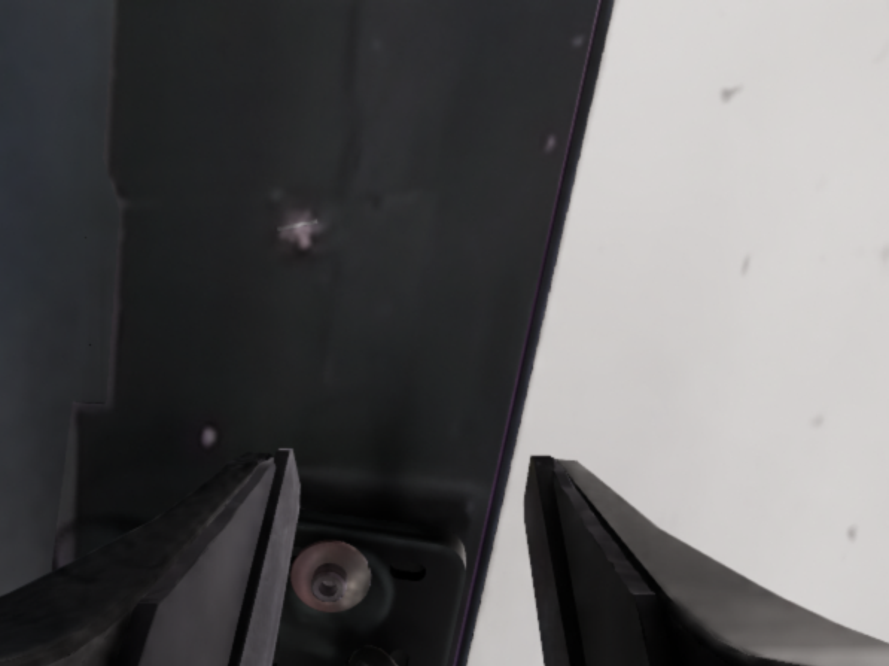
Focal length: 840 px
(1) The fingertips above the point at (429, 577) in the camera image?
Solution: Yes.
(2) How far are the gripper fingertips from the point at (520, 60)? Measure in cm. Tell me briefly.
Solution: It measures 13.7 cm.
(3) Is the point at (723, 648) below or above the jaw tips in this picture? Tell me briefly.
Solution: The point at (723, 648) appears below the jaw tips in the picture.
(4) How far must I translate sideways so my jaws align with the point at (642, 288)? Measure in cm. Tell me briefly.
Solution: Close to 6.7 cm to the right.
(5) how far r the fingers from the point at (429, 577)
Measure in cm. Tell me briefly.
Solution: My estimate: 12.3 cm.
